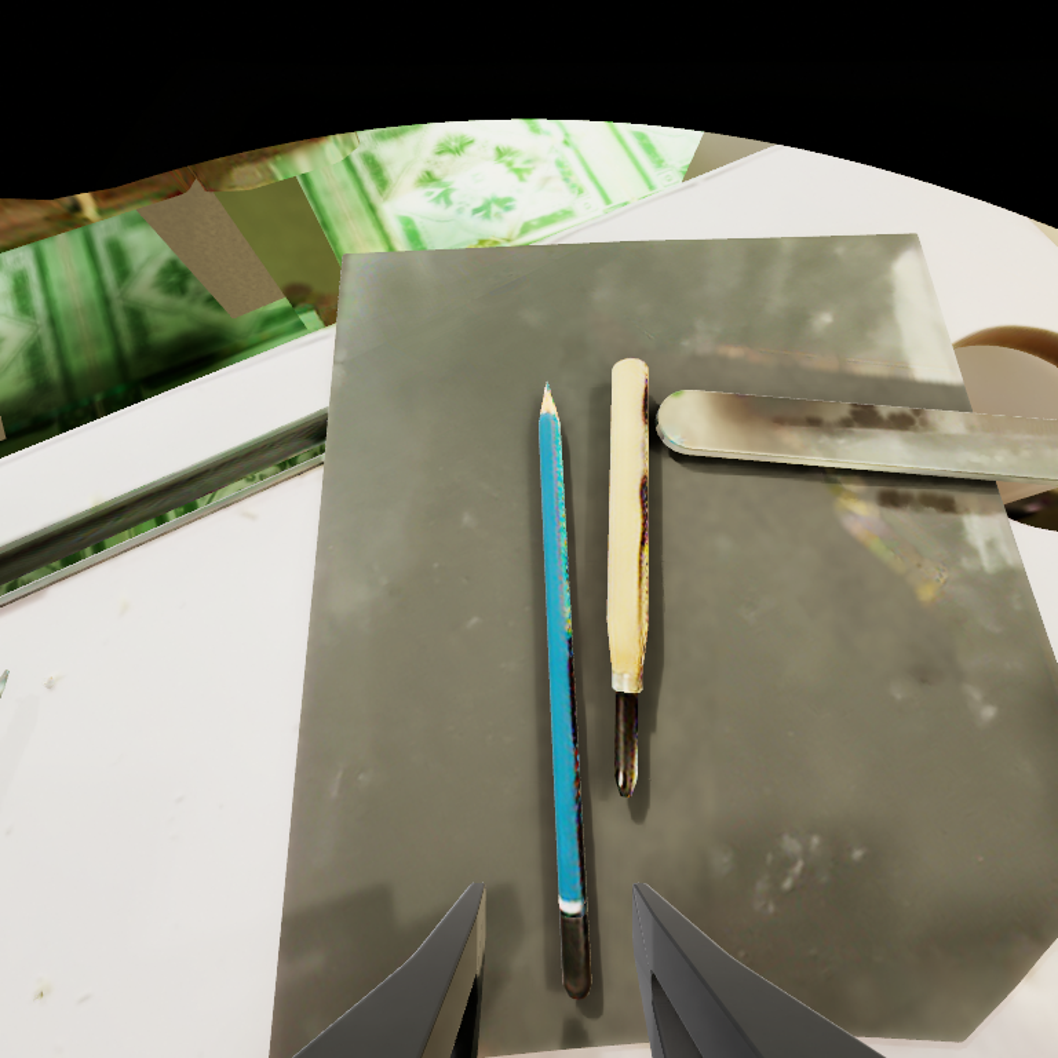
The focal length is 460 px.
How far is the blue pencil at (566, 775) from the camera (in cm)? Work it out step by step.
Physical size: about 17.6 cm
Opposite edges: (547, 381), (578, 1000)
Apparent size = sqrt((578 - 547)^2 + (1000 - 381)^2) = 620 px
Depth = focal length * physical size / apparent size = 460 * 17.6 / 620 = 13.1 cm
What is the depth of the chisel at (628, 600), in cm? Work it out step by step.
Physical size: about 13.6 cm
Opposite edges: (628, 358), (628, 797)
Apparent size = 797 - 358 = 439 px
Depth = focal length * physical size / apparent size = 460 * 13.6 / 439 = 14.3 cm
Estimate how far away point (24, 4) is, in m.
0.01
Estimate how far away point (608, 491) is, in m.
0.16
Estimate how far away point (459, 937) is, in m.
0.07
